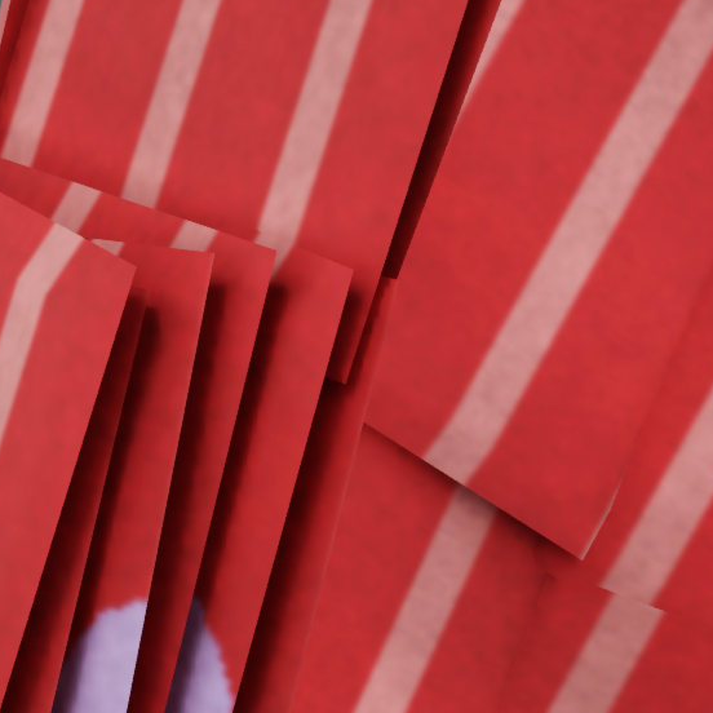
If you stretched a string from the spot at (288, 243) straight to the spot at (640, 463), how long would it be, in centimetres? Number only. 16.9
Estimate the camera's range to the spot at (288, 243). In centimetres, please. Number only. 41.8
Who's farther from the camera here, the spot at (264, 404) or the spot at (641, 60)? spot at (641, 60)
